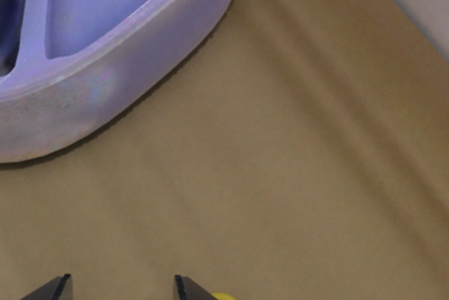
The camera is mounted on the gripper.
For alignment with pixel (430, 247), is a left correction of the hand required?
No
In the direction the gripper is pointing, how far off is pixel (411, 209)? (in inches)
2
Robot, how far forward along the gripper's pointing direction is pixel (430, 247) from your fingertips? (in inches)
2
What lateral offset separates pixel (411, 209) from the gripper's fingertips? (in inches) Use signs: + is right.
3
Would the tool's pointing direction hit within 1 inch of pixel (374, 164)?
No
